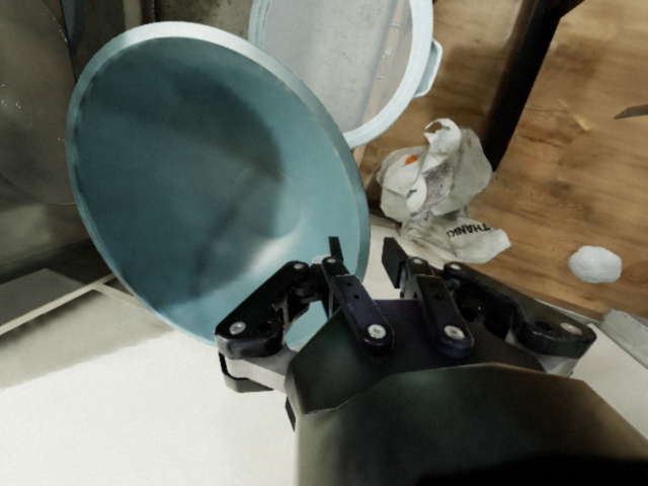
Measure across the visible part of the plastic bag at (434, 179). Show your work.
True span ≈ 27.3 cm
Opposite edges: (409, 146), (457, 209)
Span in the image = √((457 - 409)² + (209 - 146)²) = 79 px
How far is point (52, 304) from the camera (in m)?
0.250
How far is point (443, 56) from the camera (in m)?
0.868
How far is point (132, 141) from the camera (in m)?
0.237
